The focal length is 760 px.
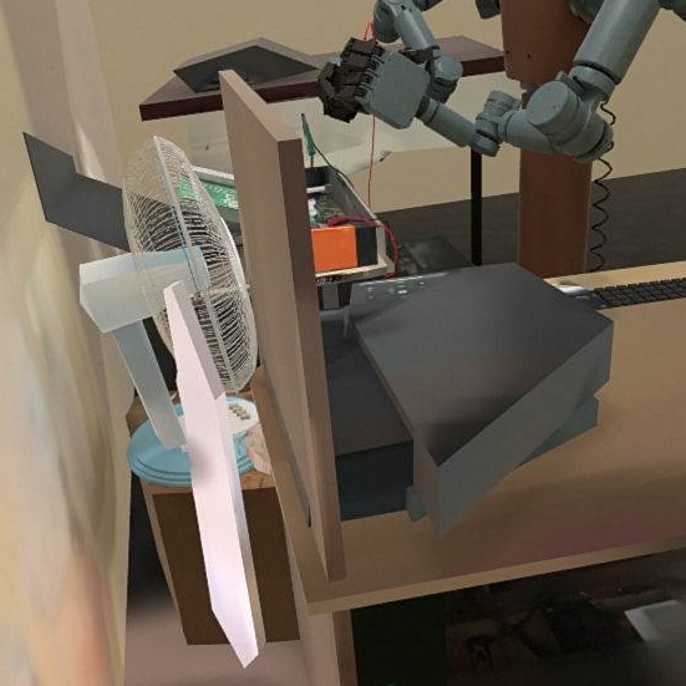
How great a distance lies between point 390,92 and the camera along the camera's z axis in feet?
4.281

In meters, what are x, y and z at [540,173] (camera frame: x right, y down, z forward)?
(0.428, -0.366, 1.636)

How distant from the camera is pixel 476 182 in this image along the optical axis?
2.486 metres

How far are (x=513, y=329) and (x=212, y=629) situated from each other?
35.11 inches

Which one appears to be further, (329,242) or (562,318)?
(329,242)

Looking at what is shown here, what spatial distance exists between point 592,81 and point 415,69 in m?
0.313

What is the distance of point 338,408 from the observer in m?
0.766

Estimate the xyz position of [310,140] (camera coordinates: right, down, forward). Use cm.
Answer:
(-8.1, -50.5, 188.5)

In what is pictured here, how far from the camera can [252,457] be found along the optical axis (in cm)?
131.4

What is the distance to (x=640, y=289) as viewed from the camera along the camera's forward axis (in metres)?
1.226

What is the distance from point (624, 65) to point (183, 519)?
3.342 feet

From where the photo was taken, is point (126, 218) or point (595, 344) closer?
point (595, 344)

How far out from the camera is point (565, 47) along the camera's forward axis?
146.3 centimetres

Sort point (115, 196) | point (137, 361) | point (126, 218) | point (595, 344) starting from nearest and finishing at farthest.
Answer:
point (595, 344) → point (126, 218) → point (137, 361) → point (115, 196)

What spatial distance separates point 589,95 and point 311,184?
0.872m

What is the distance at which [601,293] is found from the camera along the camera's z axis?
122.5 cm

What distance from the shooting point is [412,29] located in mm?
1674
